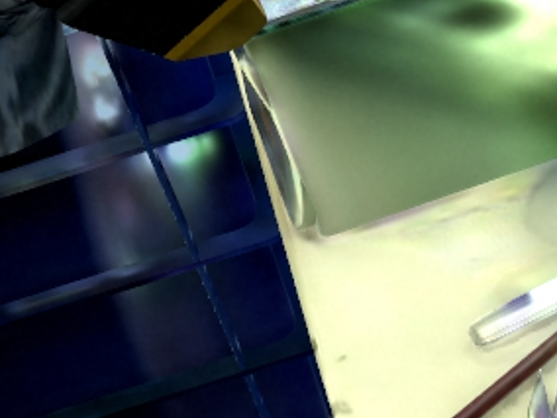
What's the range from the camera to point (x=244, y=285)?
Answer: 1.83 metres.
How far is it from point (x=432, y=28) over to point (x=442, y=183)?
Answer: 0.08 metres.
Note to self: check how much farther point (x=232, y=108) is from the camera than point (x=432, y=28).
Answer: 0.45 metres.
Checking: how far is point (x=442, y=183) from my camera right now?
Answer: 1.31 metres.
